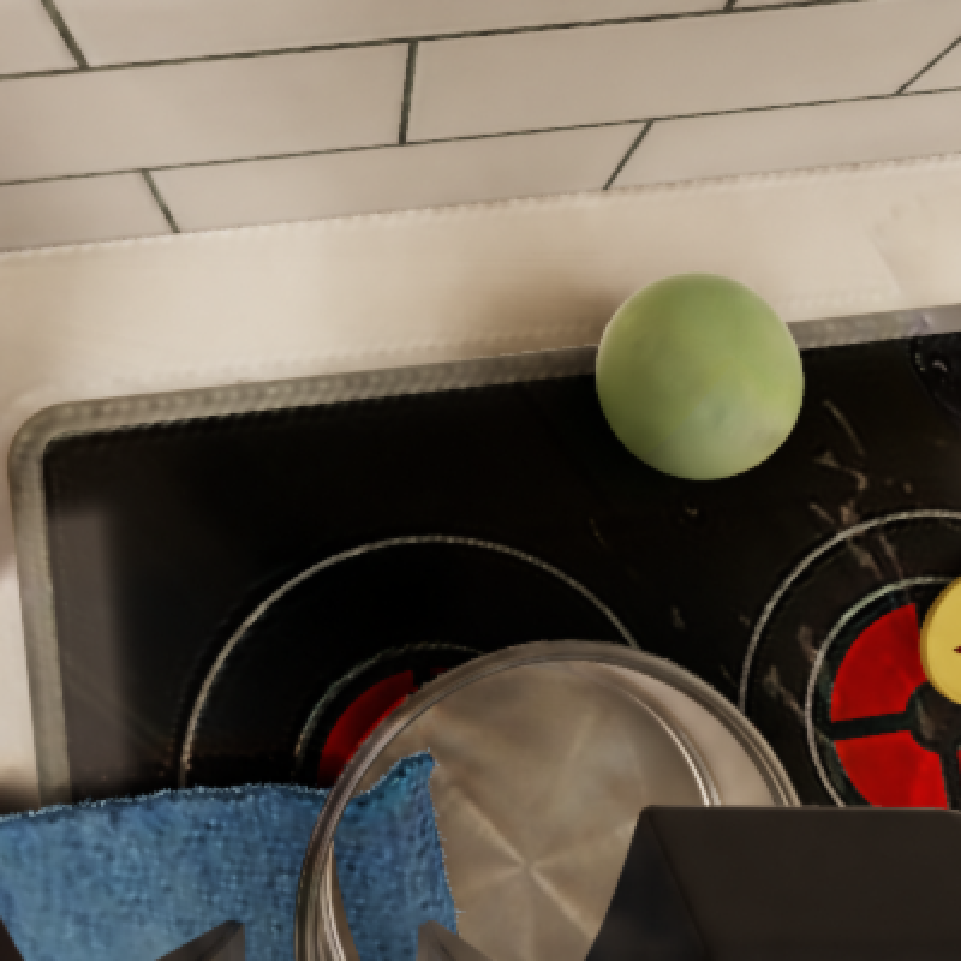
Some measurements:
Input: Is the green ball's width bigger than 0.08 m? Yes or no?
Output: no
